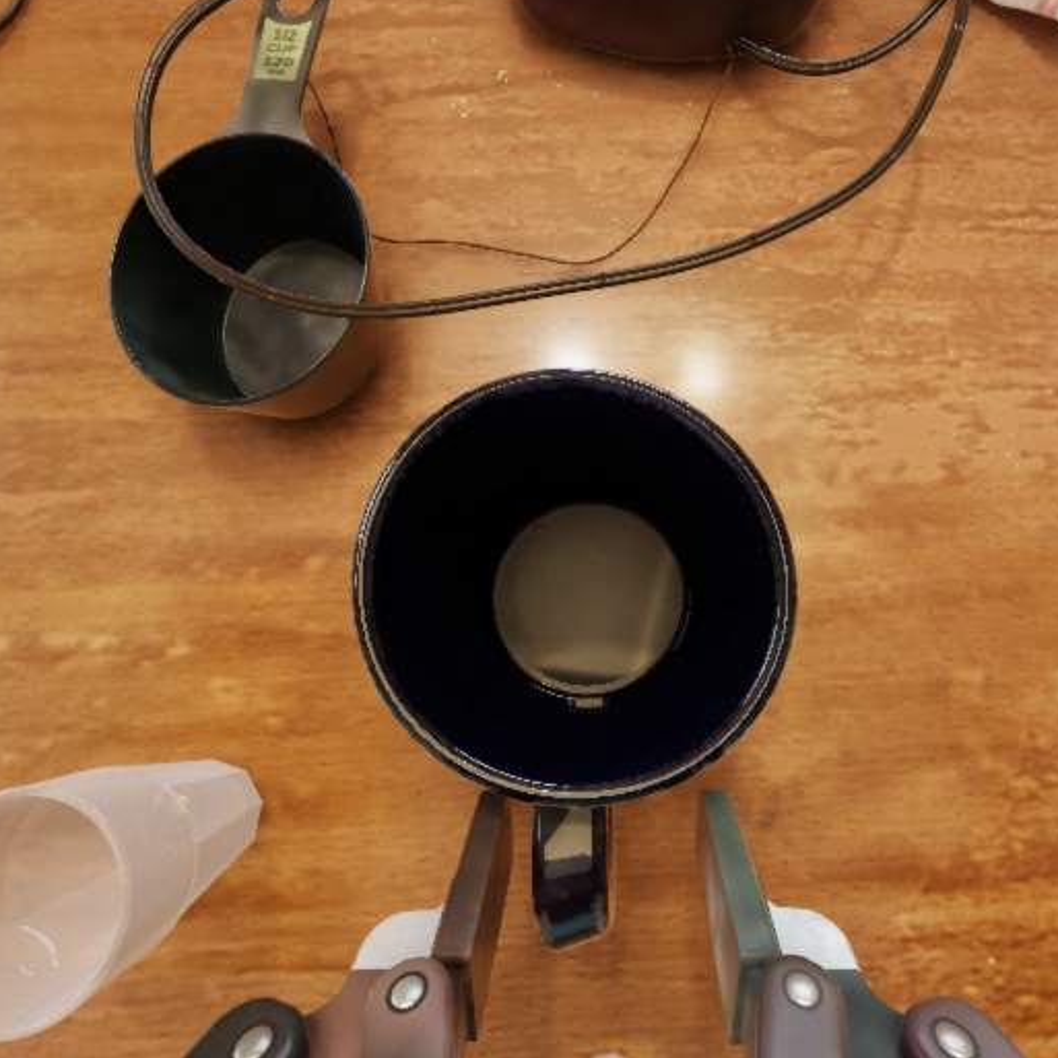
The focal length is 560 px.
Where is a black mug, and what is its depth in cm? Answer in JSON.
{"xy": [531, 522], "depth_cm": 19.6}
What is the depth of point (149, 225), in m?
0.182
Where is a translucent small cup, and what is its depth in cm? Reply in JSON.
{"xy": [50, 877], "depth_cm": 15.0}
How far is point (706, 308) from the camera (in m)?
0.215
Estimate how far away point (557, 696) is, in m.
0.187
